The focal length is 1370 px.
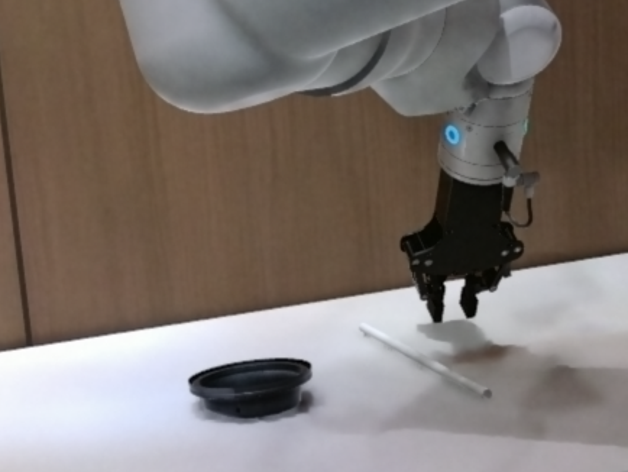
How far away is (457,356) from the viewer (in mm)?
1069

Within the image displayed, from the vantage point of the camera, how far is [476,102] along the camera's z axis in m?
0.898

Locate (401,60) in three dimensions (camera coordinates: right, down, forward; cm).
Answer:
(4.5, -9.1, 71.0)

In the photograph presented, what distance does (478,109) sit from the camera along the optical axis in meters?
0.916

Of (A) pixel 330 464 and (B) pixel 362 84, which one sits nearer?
(B) pixel 362 84

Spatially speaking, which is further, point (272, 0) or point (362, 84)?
point (362, 84)

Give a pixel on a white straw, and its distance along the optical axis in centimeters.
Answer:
(389, 343), 110.1 centimeters

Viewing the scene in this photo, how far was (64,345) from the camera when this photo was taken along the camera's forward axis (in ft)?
3.889

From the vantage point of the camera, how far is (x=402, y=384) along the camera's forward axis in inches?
39.72

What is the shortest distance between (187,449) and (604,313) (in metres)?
0.430

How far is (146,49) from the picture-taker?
597mm

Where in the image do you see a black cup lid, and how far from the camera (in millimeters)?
(219, 395), 943 millimeters

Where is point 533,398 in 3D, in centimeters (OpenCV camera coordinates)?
(15.2, 11.3, 95.6)

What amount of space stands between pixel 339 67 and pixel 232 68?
0.283 ft

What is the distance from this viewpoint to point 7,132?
3.786ft

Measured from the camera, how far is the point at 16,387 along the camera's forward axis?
106.9 centimetres

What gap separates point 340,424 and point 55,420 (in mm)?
210

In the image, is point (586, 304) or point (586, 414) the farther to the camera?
point (586, 304)

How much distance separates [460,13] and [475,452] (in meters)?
0.278
